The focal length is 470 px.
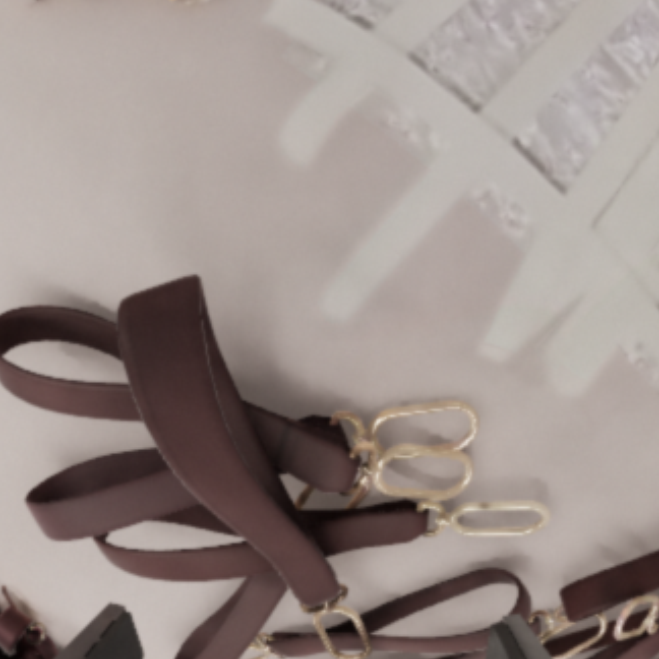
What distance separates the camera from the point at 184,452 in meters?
0.116

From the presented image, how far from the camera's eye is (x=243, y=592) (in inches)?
8.07

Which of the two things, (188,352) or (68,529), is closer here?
(188,352)

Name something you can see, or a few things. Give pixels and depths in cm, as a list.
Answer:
- brown loop strap (173,312): 9.7 cm

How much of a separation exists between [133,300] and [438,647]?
201 mm

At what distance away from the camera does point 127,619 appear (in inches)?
3.28

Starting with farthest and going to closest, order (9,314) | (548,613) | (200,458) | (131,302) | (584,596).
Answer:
(548,613)
(584,596)
(9,314)
(200,458)
(131,302)

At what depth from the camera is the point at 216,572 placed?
0.171 m

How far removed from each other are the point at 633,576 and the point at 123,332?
9.22 inches

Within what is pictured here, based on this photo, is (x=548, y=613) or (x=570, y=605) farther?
(x=548, y=613)

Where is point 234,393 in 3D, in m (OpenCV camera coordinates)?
(-0.032, 0.022, 0.155)

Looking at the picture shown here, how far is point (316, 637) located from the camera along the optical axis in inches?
8.47

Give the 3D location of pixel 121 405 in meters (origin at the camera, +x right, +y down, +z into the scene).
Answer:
(-0.075, 0.027, 0.155)

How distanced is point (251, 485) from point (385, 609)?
0.452 feet

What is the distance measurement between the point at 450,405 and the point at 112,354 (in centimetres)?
13.7

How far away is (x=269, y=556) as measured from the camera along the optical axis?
0.161m

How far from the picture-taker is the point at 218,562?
0.170 meters

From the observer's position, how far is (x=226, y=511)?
0.453ft
